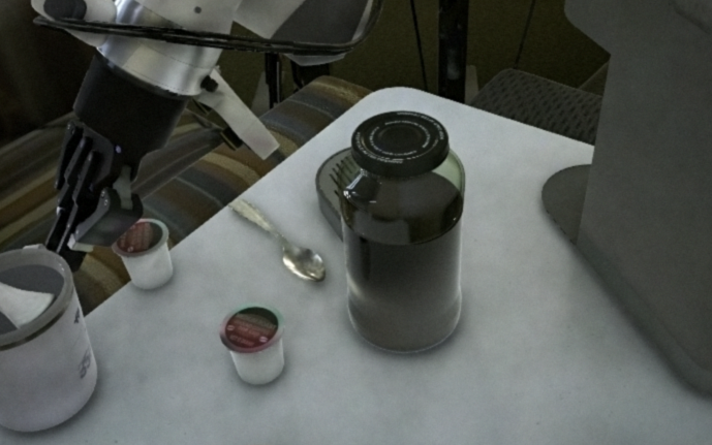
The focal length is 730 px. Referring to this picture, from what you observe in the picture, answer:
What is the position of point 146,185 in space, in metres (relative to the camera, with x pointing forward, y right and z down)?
(1.161, -0.334, -0.059)

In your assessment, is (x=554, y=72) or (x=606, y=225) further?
(x=554, y=72)

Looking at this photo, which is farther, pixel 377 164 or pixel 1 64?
pixel 1 64

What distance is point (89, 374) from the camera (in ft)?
1.829

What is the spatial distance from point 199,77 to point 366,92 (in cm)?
48.4

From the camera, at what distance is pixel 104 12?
49.9 centimetres

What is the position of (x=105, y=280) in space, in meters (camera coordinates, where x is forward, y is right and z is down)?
(0.737, -0.253, 0.059)

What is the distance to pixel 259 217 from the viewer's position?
0.705 m

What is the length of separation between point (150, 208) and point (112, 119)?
30.6cm

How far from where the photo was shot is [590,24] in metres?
0.541

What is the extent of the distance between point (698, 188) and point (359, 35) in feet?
0.934

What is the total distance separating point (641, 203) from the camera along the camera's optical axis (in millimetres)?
540

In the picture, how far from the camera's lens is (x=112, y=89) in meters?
0.515

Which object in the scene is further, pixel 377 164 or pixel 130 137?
pixel 130 137

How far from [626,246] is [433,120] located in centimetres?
19.1

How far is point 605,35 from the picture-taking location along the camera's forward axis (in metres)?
0.528

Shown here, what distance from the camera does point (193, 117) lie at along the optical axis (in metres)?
1.339

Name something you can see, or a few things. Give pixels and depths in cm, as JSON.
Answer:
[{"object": "white container", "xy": [52, 356], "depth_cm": 51.2}, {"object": "silver spoon", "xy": [313, 264], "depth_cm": 66.0}, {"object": "white coffee pod", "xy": [159, 273], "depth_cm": 64.5}]
